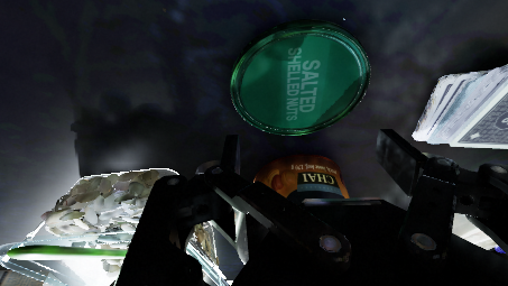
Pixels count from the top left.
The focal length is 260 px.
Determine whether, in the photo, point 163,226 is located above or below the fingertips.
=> below
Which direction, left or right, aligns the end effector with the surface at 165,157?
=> left
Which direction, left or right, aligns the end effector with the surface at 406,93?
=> right
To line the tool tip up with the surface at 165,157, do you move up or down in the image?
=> down
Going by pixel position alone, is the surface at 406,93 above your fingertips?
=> yes
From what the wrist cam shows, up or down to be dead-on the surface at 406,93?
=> up
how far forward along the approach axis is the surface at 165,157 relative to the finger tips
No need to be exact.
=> 3cm
